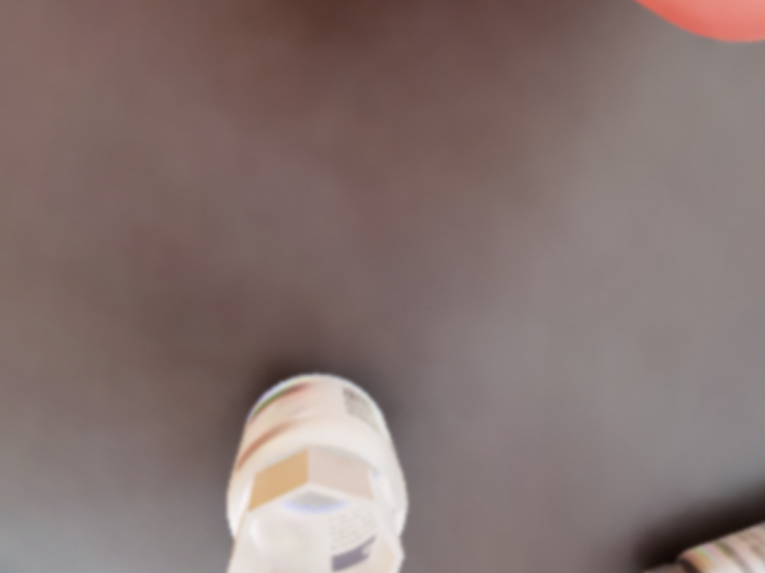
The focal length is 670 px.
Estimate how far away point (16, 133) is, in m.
0.149
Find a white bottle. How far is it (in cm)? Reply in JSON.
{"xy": [314, 549], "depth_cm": 15.1}
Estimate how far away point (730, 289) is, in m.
0.165
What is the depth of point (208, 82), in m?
0.149
